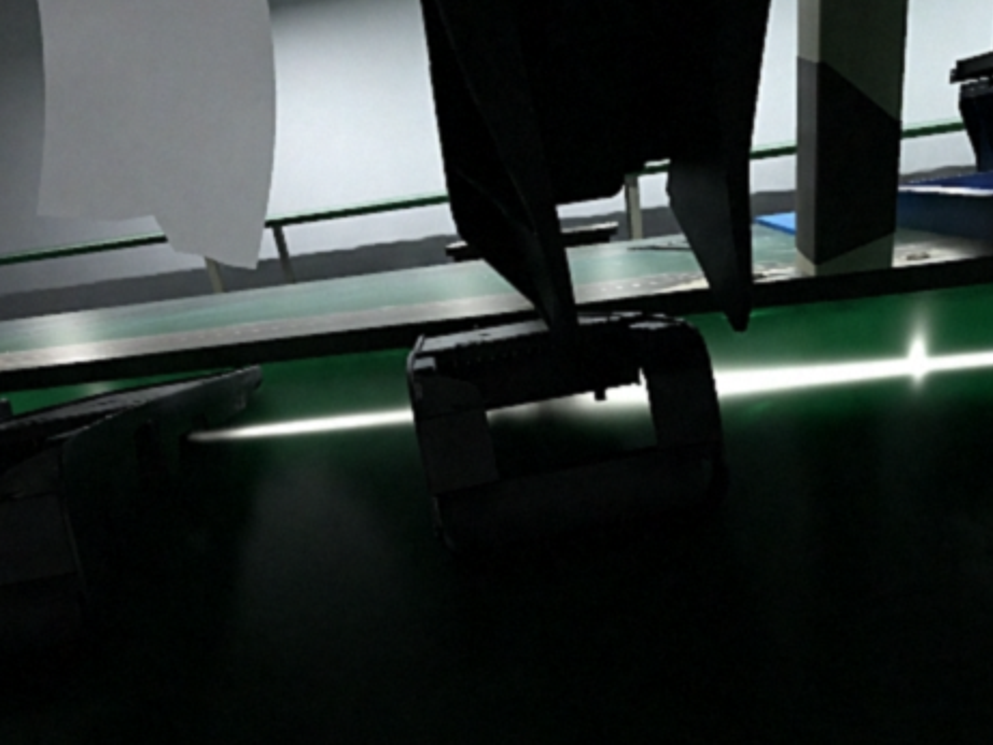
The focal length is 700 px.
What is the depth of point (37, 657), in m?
0.163
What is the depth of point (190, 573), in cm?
19.7
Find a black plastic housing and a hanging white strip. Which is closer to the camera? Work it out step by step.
Black plastic housing: pixel (453, 442), depth ≈ 17.2 cm
Hanging white strip: pixel (136, 72), depth ≈ 34.8 cm
Compare the depths: 17.2 < 34.8
Answer: black plastic housing
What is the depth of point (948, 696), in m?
0.121
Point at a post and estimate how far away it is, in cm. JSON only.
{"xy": [849, 233], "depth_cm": 36.0}
